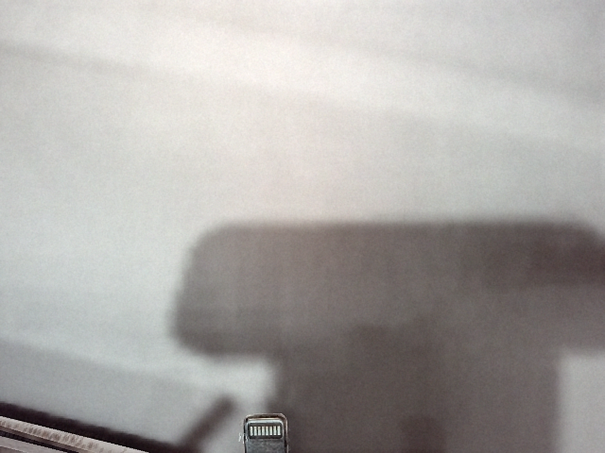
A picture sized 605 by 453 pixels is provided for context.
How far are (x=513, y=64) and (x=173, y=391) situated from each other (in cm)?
8.7

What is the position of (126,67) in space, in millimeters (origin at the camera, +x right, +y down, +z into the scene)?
(-32, -29, 123)

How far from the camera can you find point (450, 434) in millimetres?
130

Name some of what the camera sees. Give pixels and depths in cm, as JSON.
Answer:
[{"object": "charging plug", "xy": [259, 426], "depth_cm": 10.4}]

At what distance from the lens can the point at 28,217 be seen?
0.416ft

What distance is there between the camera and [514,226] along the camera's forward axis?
0.409 ft

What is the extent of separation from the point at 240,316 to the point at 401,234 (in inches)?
1.32

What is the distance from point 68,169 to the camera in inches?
4.94

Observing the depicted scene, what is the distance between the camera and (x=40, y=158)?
12.5 cm

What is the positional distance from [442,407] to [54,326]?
0.246 ft

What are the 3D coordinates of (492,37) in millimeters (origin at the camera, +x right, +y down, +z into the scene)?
(34, -33, 121)

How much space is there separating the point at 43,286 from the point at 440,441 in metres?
0.080

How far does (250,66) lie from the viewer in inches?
4.82

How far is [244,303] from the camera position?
128 mm

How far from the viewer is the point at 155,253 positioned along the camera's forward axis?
0.417ft
